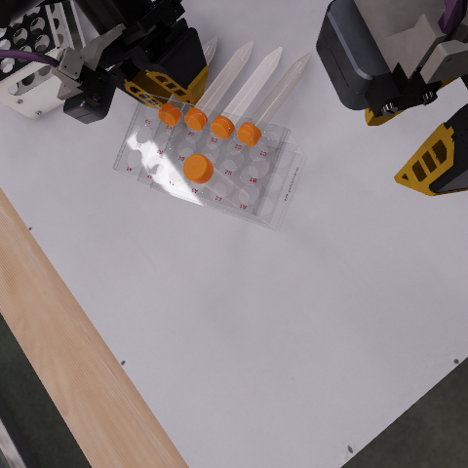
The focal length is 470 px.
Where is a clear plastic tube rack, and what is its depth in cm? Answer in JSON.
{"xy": [275, 170], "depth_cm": 38.5}
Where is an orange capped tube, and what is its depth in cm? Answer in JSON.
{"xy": [231, 67], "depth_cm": 46.8}
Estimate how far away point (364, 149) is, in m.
0.434
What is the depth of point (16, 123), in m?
0.587
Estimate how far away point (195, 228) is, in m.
0.480
